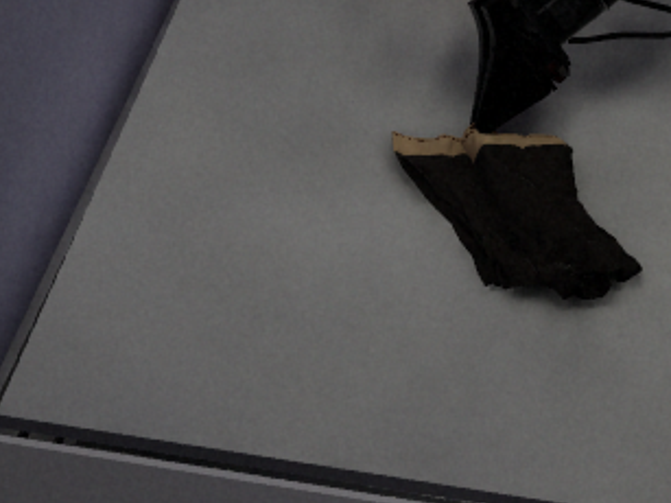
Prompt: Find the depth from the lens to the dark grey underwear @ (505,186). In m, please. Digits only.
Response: 3.60

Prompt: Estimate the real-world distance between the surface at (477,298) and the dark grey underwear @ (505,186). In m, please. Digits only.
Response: 0.13

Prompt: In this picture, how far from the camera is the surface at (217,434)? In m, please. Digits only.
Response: 3.37

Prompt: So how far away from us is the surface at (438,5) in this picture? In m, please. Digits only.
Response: 3.89

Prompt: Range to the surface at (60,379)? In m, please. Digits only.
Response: 3.42

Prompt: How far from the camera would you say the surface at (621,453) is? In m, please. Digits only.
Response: 3.37

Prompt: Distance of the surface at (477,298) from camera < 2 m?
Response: nope

